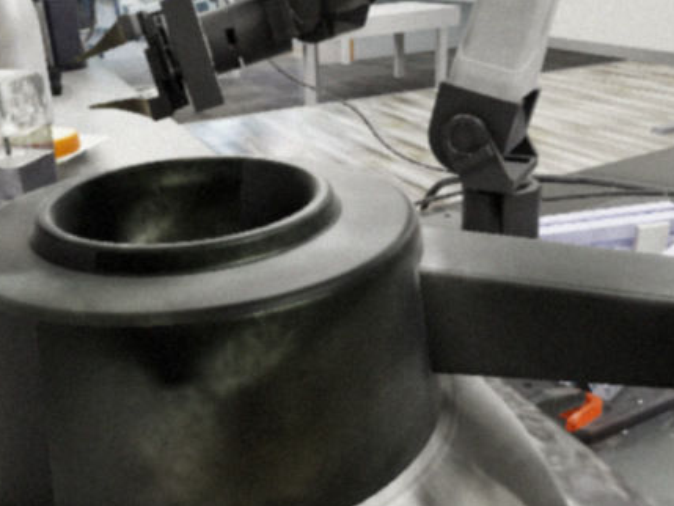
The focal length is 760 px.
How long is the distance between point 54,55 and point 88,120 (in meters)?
0.257

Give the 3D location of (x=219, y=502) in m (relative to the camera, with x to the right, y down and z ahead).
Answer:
(-0.018, 0.038, 0.114)

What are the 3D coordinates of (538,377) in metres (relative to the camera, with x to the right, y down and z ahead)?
(0.035, 0.022, 0.140)

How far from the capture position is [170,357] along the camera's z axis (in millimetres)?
106

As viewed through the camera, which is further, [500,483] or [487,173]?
[487,173]

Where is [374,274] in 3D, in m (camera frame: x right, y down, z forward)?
(0.006, 0.003, 0.121)

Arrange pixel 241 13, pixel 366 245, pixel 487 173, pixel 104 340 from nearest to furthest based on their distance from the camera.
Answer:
1. pixel 104 340
2. pixel 366 245
3. pixel 487 173
4. pixel 241 13

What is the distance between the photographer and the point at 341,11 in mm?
636

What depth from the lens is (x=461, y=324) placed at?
0.138 meters

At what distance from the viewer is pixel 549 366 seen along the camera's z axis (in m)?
0.139

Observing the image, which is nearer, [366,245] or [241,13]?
[366,245]

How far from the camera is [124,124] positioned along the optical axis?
102.0cm

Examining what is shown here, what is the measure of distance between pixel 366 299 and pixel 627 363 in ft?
0.163

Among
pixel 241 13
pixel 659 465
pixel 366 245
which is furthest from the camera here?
pixel 241 13

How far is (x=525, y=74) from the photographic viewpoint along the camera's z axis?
57.5cm

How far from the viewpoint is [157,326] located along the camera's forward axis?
0.346 ft

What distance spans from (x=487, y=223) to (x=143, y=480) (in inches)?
21.12

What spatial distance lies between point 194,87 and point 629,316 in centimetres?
51.4

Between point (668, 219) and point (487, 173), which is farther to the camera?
point (668, 219)

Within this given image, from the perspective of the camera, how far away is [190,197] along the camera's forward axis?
0.553 feet

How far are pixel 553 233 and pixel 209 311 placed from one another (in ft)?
2.297

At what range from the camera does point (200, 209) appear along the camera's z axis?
0.555 feet
